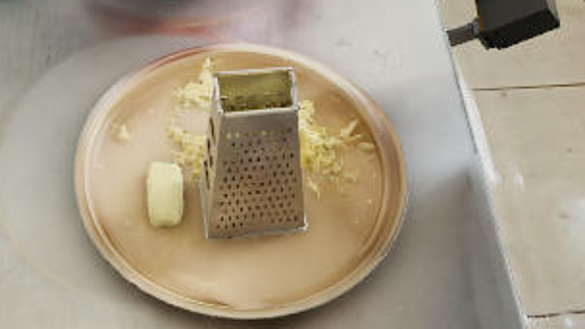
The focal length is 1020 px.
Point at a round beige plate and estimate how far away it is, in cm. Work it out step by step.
Position in the image: (135, 249)
Endpoints: (75, 181), (407, 181)
Span in pixels = 407 − 75 = 332 px
Actual span ≈ 28.2 cm
Distance = focal length × actual span ÷ span in pixels = 1020 × 28.2 ÷ 332 = 86.6 cm
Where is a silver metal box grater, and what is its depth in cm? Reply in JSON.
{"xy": [247, 89], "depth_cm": 77.6}
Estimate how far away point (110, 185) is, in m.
0.872
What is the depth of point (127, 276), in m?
0.801
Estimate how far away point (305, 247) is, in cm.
84.5
